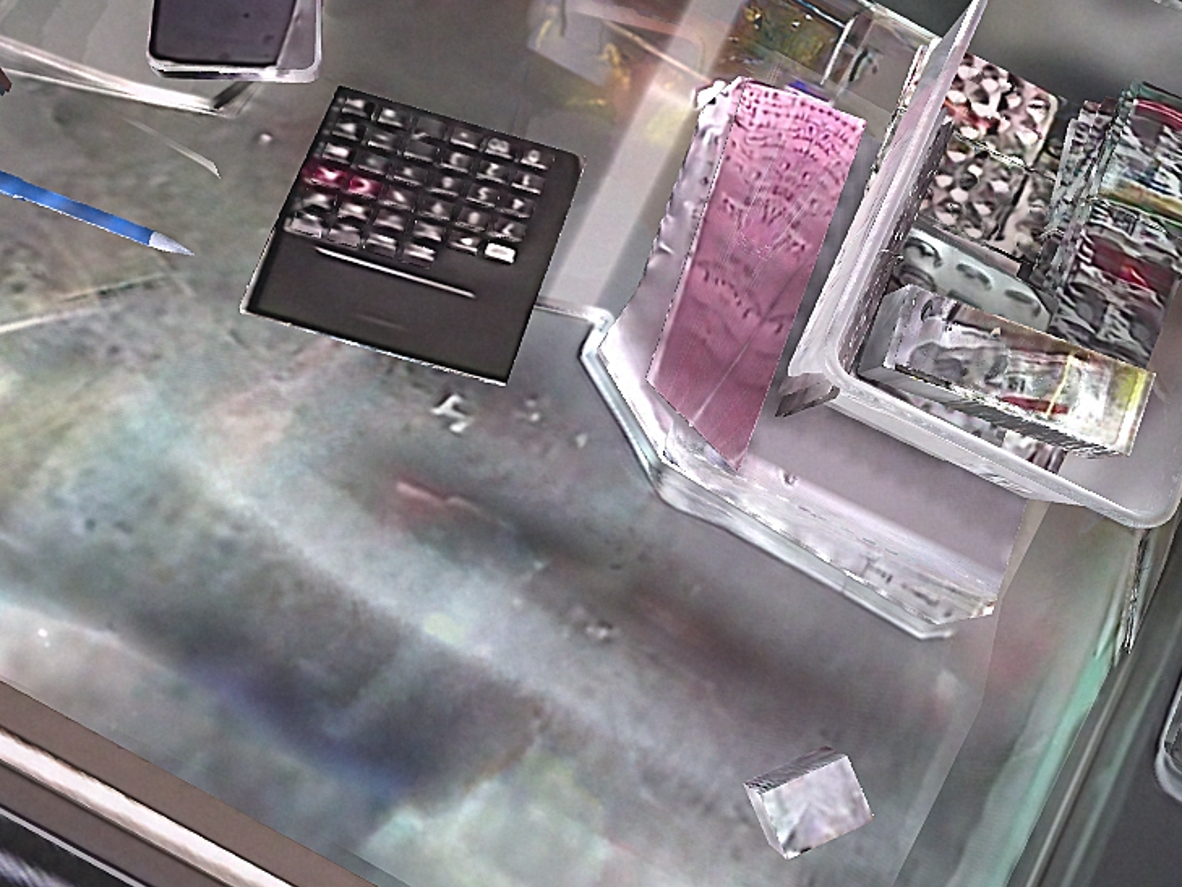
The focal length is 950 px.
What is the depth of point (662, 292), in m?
0.483
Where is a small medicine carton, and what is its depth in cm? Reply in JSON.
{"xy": [1100, 419], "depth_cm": 40.3}
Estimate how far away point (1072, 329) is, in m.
0.444
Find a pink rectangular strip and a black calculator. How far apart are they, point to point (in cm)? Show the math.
Pink rectangular strip: pixel (761, 185), depth ≈ 49.0 cm
Black calculator: pixel (443, 206), depth ≈ 48.0 cm
Offset in the image plane ≈ 16.5 cm
Depth offset = 49.0 - 48.0 = 1.0 cm
Straight-line distance = √(offset in the image plane² + depth offset²) = √(16.5² + 1.0²) = 16.5 cm
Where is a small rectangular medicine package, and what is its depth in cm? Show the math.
Position in the image: (973, 360)
Edge pixels: (906, 325), (1080, 389)
Span in the image = √((1080 - 906)² + (389 - 325)²) = 185 px
Real span ≈ 7.8 cm
Depth = focal length × real span / span in the image = 950 × 7.8 / 185 = 40.1 cm
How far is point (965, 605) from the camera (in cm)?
47.1
